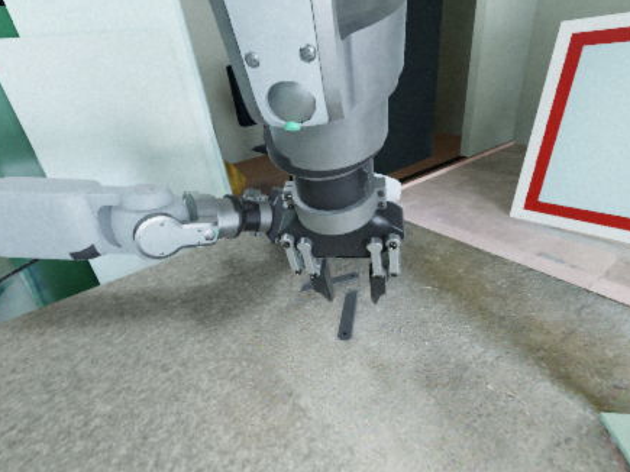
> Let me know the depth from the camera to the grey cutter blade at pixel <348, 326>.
410 millimetres
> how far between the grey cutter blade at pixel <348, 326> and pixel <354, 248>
197 millimetres
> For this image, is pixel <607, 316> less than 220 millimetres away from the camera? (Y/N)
N
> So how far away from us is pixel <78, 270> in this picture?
1118 millimetres
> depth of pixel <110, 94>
1038 millimetres
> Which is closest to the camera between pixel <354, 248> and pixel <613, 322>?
pixel <354, 248>
